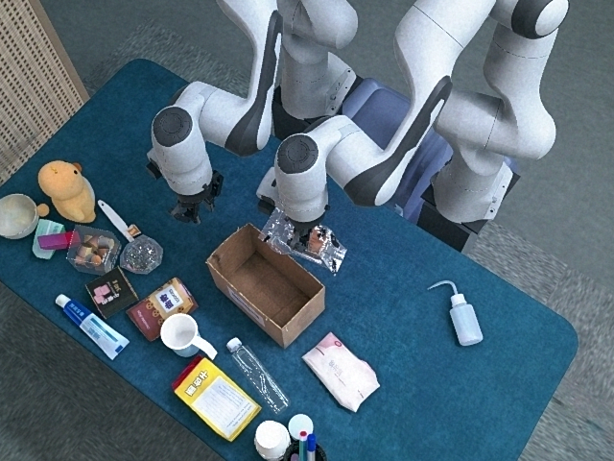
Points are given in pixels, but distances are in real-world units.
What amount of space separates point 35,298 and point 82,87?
1.11 meters

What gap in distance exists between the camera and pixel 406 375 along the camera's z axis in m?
1.52

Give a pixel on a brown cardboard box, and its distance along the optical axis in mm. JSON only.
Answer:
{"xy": [242, 273], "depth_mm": 1630}

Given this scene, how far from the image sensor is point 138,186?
1.74 meters

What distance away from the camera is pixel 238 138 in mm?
1184

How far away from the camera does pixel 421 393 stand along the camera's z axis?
1506mm

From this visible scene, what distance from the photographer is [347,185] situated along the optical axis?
3.743 ft

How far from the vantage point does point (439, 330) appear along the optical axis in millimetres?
1565

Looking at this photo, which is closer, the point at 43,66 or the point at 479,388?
the point at 479,388

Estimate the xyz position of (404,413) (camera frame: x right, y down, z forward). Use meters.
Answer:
(0.215, 0.403, 1.488)

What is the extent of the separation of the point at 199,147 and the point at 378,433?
741mm

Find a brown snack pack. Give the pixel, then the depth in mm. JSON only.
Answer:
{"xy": [144, 311], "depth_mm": 1557}

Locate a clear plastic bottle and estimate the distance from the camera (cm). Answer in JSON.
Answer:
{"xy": [254, 377], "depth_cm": 148.1}

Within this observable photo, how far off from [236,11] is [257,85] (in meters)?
0.13

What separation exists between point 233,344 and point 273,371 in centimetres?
11.1

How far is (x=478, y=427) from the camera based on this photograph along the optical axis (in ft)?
4.83

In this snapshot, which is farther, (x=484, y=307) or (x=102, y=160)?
(x=102, y=160)

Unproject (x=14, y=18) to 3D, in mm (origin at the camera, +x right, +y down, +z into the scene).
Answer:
(-876, -635, 2034)

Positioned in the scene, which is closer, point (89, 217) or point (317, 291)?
point (317, 291)

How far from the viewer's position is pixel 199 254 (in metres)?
1.66

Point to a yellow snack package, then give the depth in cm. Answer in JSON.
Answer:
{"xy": [224, 395], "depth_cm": 145.1}
